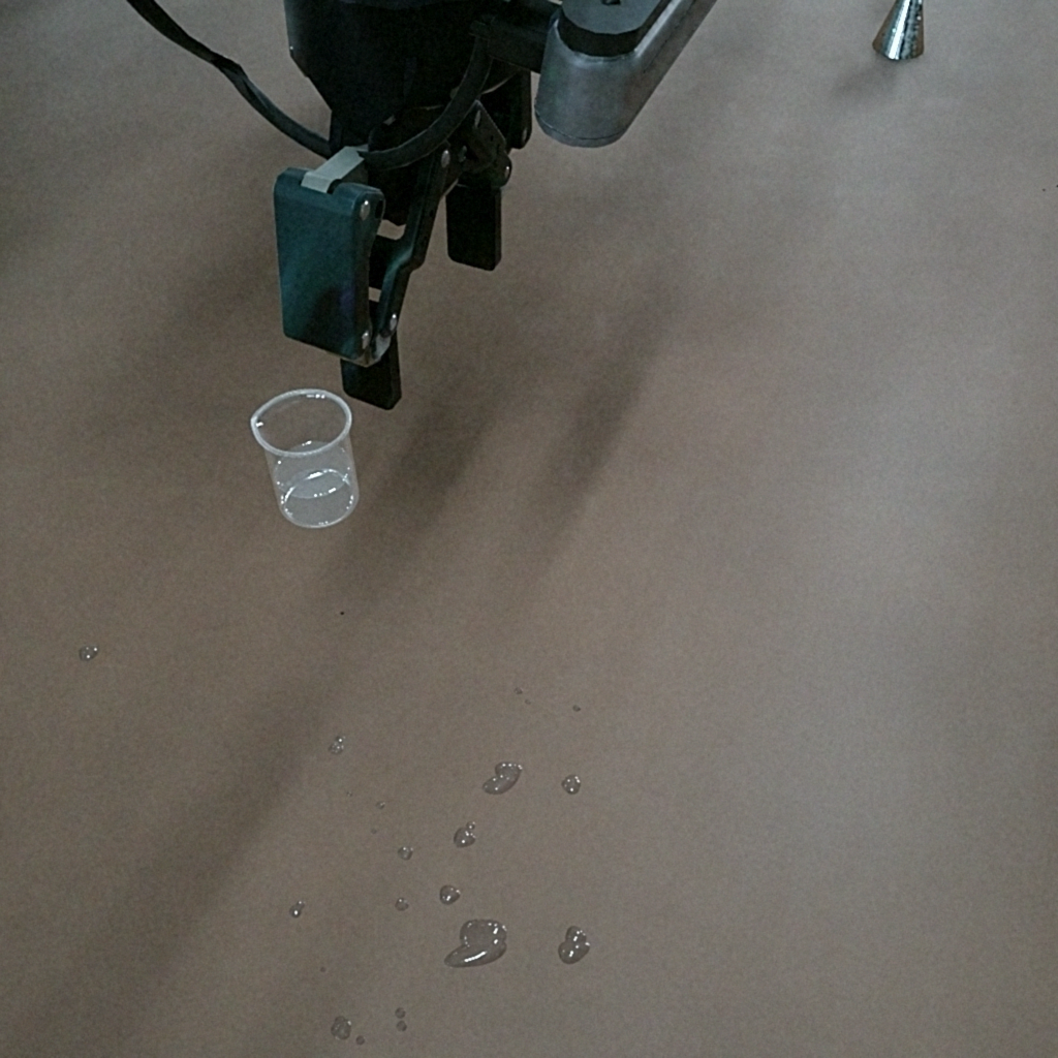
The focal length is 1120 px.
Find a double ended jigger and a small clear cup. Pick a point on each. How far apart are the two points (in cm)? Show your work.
Double ended jigger: pixel (903, 43), depth ≈ 93.4 cm
Small clear cup: pixel (308, 495), depth ≈ 57.6 cm
Gap across the image ≈ 57.5 cm
Depth gap = 93.4 - 57.6 = 35.8 cm
Straight-line distance = sqrt(gap across the image^2 + depth gap^2) = sqrt(57.5^2 + 35.8^2) = 67.7 cm
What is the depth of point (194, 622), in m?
0.559
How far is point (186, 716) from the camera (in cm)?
52.4
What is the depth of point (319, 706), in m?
0.527
